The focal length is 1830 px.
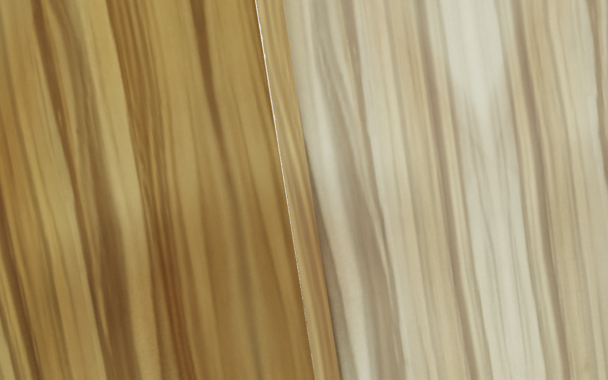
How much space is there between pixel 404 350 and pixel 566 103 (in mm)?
380

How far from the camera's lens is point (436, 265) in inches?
92.28

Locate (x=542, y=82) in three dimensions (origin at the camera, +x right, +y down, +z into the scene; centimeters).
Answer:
(30.2, -13.6, 230.4)

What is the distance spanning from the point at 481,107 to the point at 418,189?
131mm

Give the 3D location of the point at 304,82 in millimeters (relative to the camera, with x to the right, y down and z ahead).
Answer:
(0, -134, 2263)

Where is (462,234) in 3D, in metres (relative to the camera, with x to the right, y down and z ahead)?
(0.203, 0.057, 2.339)

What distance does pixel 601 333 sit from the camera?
239.7 cm

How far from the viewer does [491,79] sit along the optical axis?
90.32 inches

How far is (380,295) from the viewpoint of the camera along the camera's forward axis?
7.690 ft

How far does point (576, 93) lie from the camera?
2314mm

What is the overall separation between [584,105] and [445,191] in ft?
0.681

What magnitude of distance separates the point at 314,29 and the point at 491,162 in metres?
0.287

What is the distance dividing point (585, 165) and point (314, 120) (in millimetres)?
356

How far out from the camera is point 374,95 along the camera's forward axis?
2.279m

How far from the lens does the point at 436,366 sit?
2377 mm

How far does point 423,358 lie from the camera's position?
7.783 ft

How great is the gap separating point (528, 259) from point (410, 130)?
0.235 meters

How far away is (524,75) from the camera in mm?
2299
